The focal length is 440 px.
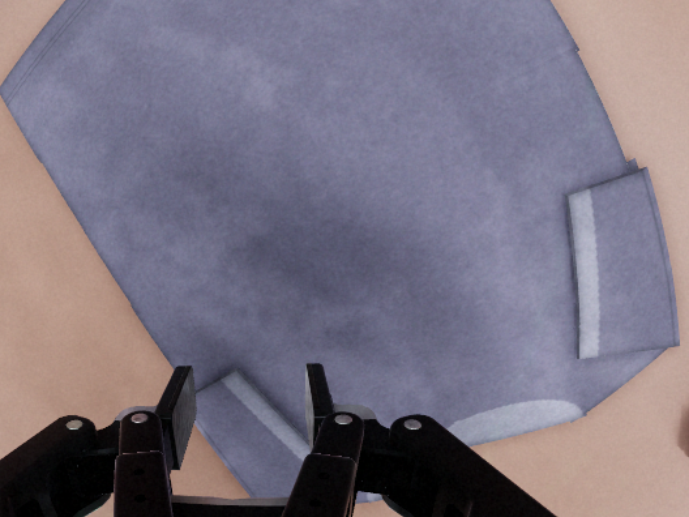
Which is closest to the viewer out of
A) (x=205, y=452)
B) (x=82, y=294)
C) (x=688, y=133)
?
(x=688, y=133)

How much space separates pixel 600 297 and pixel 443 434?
17.1 centimetres

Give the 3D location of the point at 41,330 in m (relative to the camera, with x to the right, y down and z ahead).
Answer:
(-0.236, 0.056, 0.280)

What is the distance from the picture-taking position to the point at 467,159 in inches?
8.53

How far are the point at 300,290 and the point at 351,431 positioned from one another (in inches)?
5.53

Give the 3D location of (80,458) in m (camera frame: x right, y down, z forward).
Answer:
(-0.069, 0.054, 0.093)

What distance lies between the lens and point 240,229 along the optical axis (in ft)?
0.78

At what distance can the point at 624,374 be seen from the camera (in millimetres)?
238

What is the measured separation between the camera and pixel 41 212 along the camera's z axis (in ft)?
0.83

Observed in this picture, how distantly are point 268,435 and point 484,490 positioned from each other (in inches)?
8.37

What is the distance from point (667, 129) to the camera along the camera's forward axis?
0.665ft

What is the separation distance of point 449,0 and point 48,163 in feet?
0.86

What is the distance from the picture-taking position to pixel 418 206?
226 millimetres

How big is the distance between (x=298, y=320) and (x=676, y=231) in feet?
0.79

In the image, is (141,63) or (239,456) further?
(239,456)

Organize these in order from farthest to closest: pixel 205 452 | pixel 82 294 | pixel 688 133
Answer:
pixel 205 452
pixel 82 294
pixel 688 133

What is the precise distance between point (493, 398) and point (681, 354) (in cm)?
14.5

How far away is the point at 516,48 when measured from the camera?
0.20 m

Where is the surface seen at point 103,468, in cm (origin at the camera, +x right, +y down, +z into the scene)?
(-6.4, 5.7, 9.6)

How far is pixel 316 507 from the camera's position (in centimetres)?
7.5

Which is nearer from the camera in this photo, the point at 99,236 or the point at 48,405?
the point at 99,236

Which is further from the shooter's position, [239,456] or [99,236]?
[239,456]

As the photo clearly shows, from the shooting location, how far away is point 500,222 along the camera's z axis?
0.733 feet
